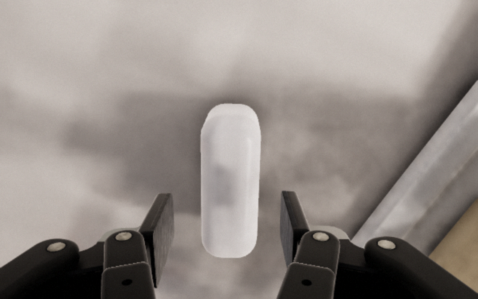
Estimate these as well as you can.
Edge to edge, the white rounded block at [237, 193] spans 2.9 centimeters.
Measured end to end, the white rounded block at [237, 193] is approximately 8.0 centimeters.
